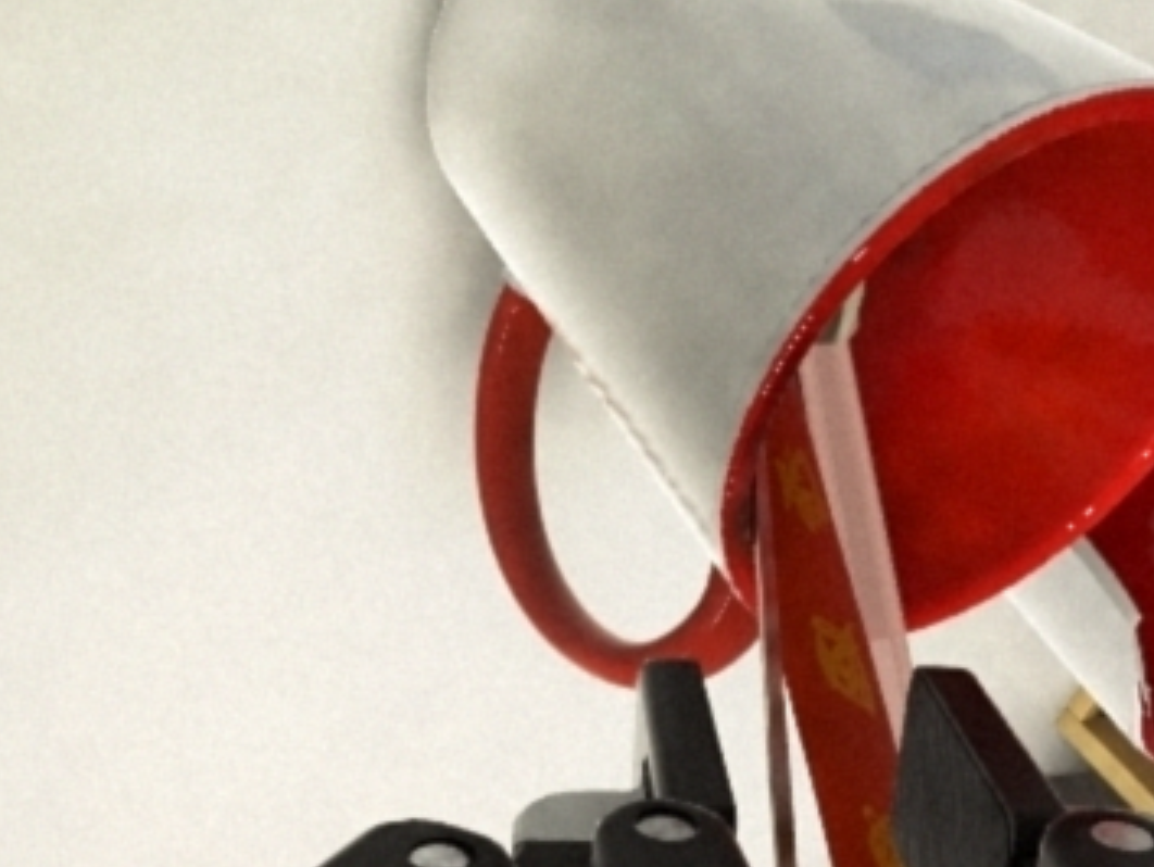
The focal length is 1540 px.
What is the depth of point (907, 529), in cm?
24.9
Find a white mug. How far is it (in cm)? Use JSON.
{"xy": [1070, 275], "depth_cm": 24.4}
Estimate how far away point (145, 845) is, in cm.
37.2
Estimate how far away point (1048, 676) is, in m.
0.536
